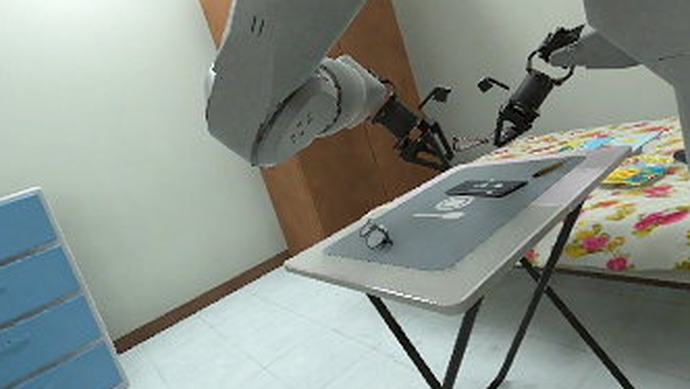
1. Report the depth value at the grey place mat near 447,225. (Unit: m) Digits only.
0.75
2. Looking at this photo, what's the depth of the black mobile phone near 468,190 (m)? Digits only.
0.88
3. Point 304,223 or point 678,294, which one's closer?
point 678,294
